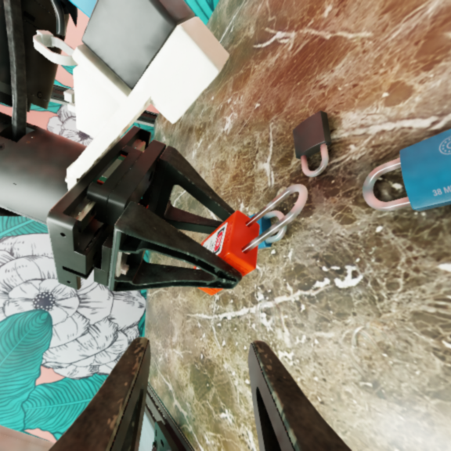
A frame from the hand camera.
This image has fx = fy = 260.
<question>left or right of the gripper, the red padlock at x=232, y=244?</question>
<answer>Right</answer>
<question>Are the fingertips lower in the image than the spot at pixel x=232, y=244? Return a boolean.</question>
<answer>True</answer>
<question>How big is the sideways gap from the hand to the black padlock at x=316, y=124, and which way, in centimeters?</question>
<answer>9.6 cm to the right</answer>
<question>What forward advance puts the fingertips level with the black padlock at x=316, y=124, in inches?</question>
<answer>Approximately 6.4 in</answer>
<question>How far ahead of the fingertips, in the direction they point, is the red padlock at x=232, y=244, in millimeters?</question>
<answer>Approximately 63 mm</answer>
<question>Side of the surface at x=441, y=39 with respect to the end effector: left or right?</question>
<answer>Right</answer>
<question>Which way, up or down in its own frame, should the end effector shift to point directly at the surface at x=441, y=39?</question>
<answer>Up</answer>
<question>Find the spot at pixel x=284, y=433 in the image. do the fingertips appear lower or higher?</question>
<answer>Higher</answer>
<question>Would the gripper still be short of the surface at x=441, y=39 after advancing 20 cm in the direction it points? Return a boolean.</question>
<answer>False</answer>
